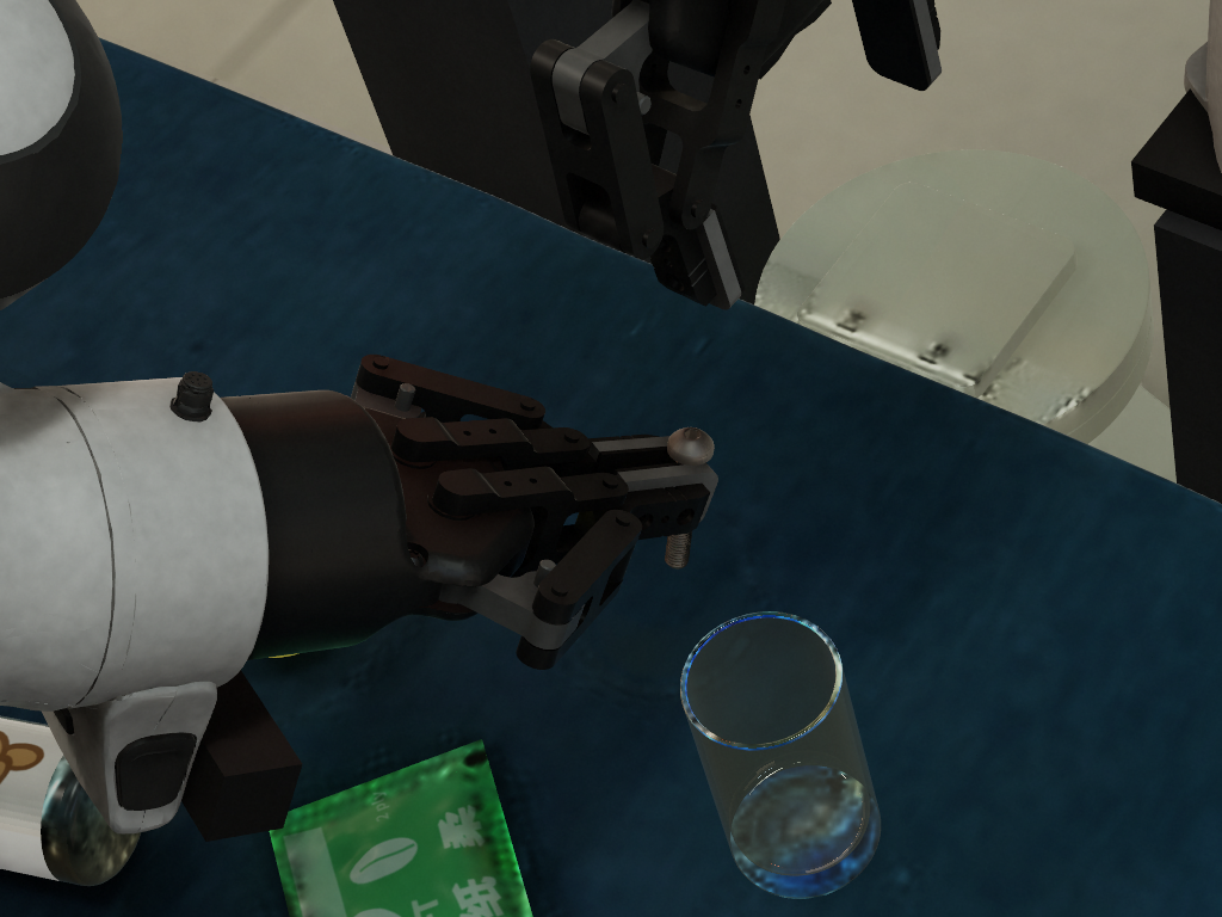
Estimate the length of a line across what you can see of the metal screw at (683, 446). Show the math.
Real size ≈ 1.4 cm
Edges: (667, 446), (713, 446)
Apparent size = 713 - 667 = 46 px
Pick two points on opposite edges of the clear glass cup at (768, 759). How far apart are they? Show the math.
Real size ≈ 5.4 cm
Edges: (707, 780), (858, 730)
Apparent size = √((858 - 707)² + (780 - 730)²) = 159 px
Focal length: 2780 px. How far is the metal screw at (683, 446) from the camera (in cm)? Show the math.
Depth = focal length × real size / apparent size = 2780 × 1.4 / 46 = 84.6 cm
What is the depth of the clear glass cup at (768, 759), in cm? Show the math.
Depth = focal length × real size / apparent size = 2780 × 5.4 / 159 = 94.4 cm
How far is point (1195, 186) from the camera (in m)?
1.125
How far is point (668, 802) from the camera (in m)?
1.021
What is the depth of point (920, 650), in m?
1.038
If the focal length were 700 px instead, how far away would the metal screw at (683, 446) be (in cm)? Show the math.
Depth = focal length × real size / apparent size = 700 × 1.4 / 46 = 21.3 cm
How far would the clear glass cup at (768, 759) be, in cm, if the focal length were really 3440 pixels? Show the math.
Depth = focal length × real size / apparent size = 3440 × 5.4 / 159 = 116.8 cm
